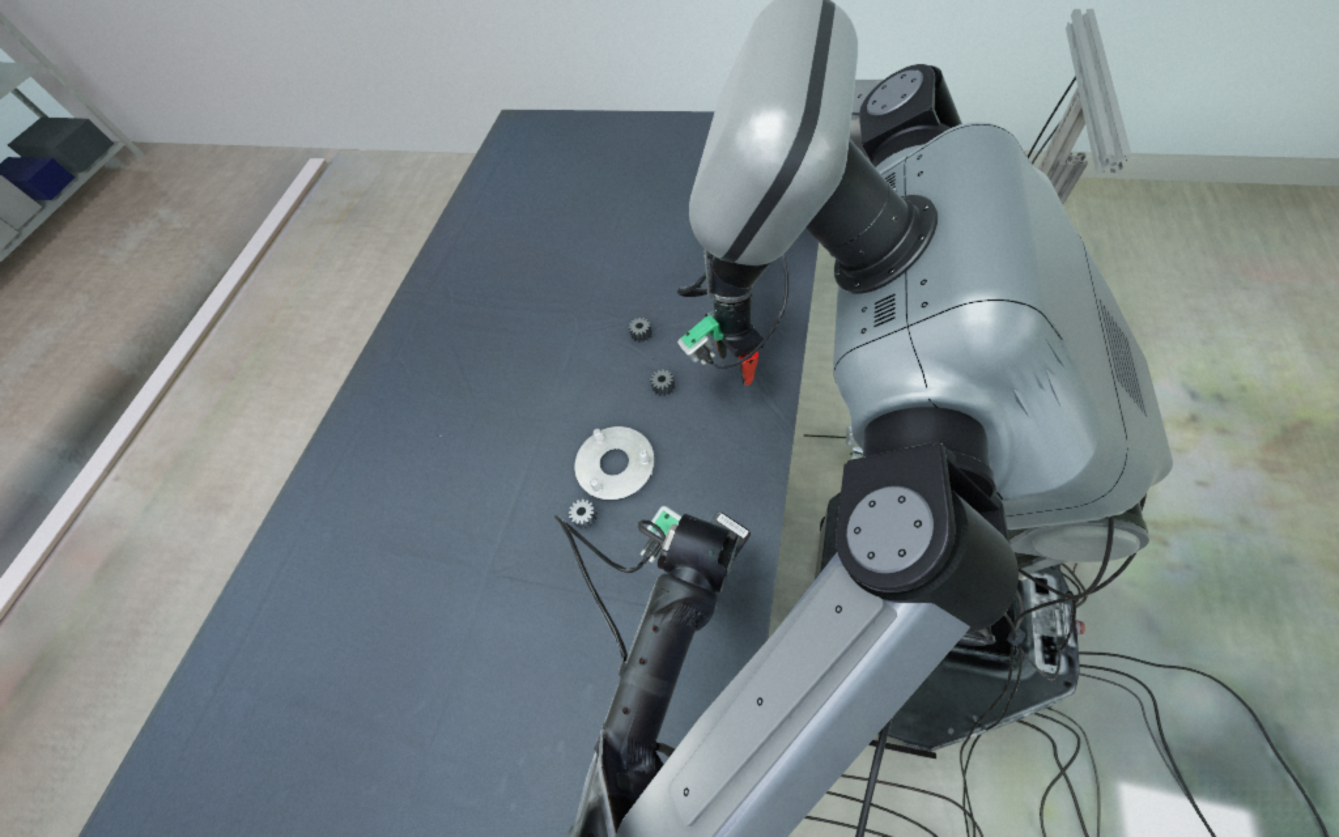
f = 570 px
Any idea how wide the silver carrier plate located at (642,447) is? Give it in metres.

About 0.138 m.

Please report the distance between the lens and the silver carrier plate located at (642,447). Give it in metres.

About 0.978 m.

